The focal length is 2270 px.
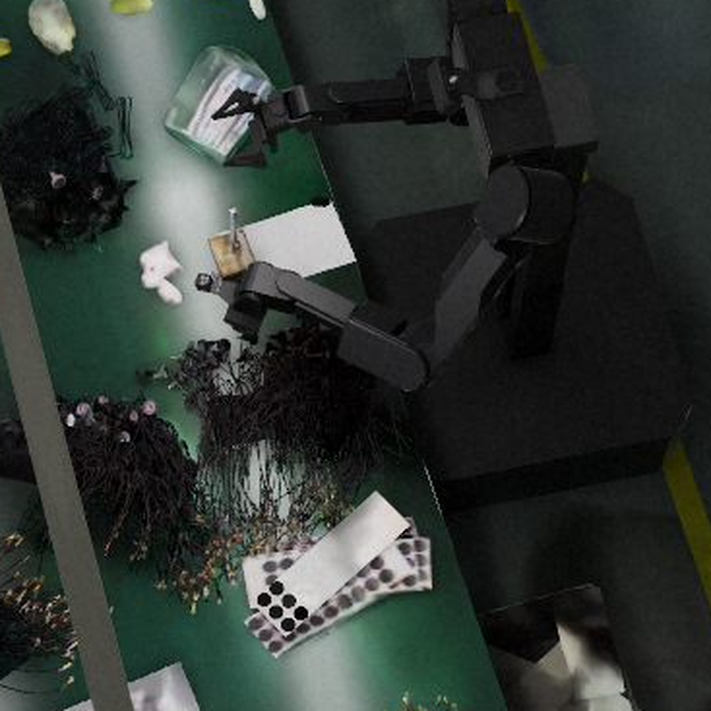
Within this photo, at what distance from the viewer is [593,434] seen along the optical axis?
15.233 feet

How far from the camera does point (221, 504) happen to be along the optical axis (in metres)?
4.05

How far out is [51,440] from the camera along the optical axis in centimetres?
245.2

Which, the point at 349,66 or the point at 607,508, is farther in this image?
the point at 349,66

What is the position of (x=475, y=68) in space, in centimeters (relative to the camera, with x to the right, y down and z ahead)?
(19.9, -47.6, 378.8)

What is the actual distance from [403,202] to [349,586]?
1382 mm

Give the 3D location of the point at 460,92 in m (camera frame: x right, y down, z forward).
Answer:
(0.171, -0.430, 3.725)

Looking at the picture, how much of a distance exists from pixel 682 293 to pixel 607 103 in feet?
1.65

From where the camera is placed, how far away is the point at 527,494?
15.711ft

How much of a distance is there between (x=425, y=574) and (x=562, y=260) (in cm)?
69.9

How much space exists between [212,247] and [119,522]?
549 mm

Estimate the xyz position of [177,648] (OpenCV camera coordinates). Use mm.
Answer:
(-310, 510, 3949)

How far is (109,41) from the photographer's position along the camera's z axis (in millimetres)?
4434

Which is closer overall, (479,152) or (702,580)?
(479,152)

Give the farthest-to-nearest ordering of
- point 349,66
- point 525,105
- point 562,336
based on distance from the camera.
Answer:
1. point 349,66
2. point 562,336
3. point 525,105

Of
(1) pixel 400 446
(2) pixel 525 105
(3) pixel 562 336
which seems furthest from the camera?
(3) pixel 562 336

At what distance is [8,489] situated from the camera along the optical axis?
4.06 m

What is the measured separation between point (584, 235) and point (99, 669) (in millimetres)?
2647

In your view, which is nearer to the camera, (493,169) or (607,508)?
(493,169)

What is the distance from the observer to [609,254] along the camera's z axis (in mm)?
4805

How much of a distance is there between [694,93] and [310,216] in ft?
4.41

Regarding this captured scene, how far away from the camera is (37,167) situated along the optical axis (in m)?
4.29

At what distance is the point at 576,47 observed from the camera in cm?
530.3
